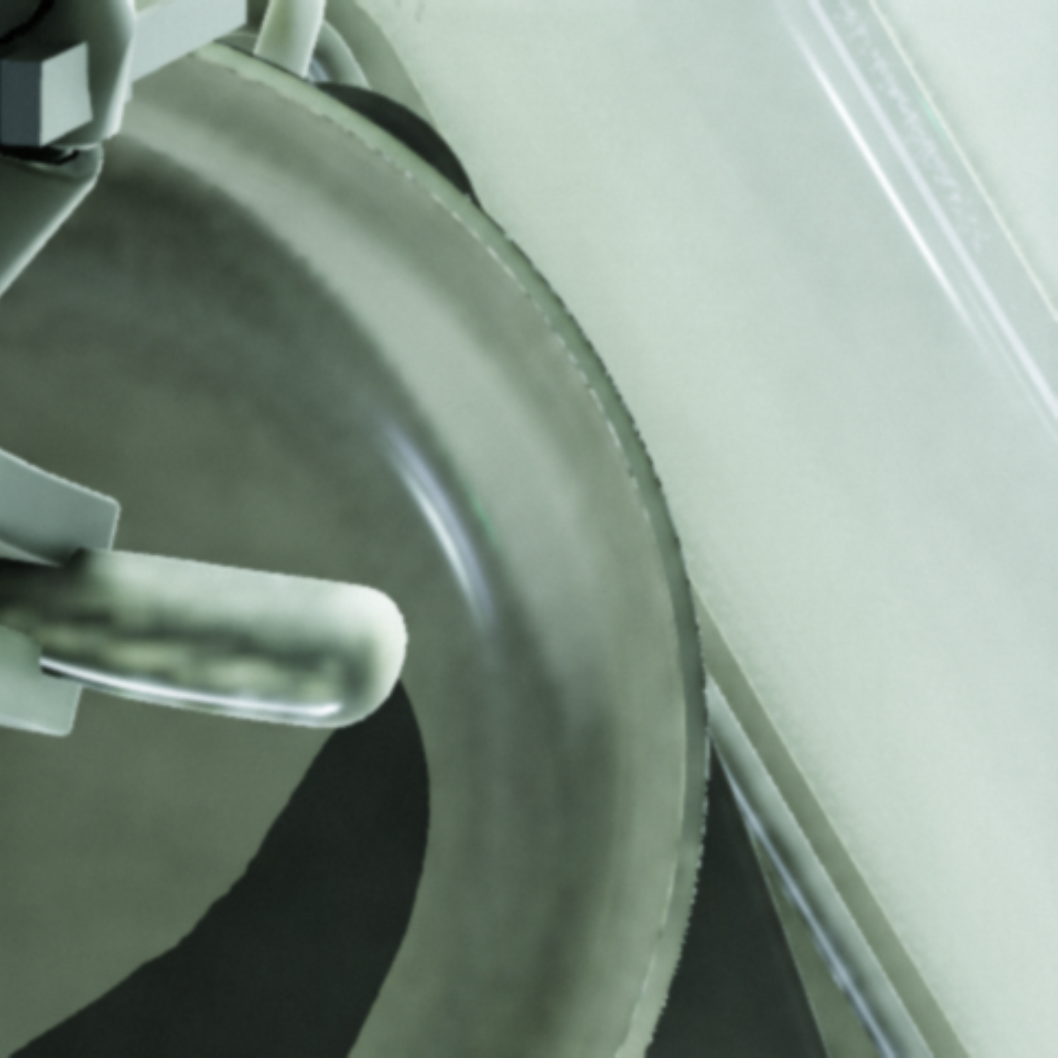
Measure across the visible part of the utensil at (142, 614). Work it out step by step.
Actual size ≈ 1.3 cm
Edges: (130, 698), (151, 555)
Size in pixels = √((151 - 130)² + (698 - 555)²) = 145 px
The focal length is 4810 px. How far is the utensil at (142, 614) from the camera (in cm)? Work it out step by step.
Distance = focal length · actual size / size in pixels = 4810 · 1.3 / 145 = 43.1 cm
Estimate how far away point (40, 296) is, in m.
0.596
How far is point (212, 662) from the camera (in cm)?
40.3
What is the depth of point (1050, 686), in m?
0.651
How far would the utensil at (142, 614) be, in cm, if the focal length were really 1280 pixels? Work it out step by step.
Distance = focal length · actual size / size in pixels = 1280 · 1.3 / 145 = 11.5 cm
